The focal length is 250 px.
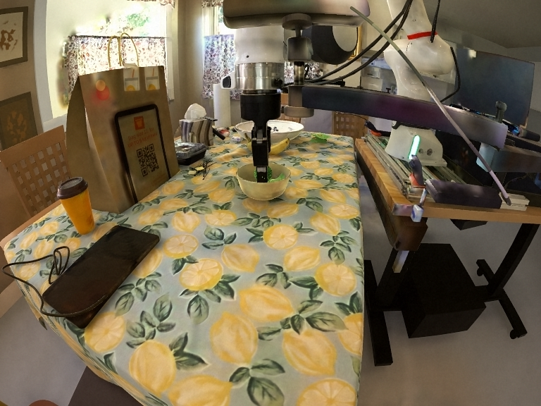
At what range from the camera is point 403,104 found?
0.691 feet

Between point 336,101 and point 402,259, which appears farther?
point 402,259

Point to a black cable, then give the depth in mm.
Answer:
[14,277], 303 mm

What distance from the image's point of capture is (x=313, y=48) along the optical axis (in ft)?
1.077

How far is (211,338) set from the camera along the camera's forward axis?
30.1 cm

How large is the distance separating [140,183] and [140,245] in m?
0.256

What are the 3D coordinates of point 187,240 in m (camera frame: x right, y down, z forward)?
(-0.176, 0.080, 0.494)

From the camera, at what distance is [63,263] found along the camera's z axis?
39.3 cm

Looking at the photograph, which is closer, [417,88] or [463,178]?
[417,88]

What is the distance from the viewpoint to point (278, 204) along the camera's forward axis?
63.2 cm

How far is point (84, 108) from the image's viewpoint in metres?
0.462

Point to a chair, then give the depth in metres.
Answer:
[36, 144], 0.836 metres

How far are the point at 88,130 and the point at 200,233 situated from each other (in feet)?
1.302

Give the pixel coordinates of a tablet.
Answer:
(112, 262)

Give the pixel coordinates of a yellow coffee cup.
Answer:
(71, 206)

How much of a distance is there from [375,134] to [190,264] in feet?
2.836

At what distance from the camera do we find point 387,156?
69.5cm

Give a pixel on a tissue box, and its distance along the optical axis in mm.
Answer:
[192, 129], 1002 mm

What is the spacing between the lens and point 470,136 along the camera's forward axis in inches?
7.38

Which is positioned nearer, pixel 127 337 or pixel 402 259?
pixel 127 337

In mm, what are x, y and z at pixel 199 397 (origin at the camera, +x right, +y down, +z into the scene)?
(-85, 234, 222)

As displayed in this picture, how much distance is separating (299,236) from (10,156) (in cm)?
135.0
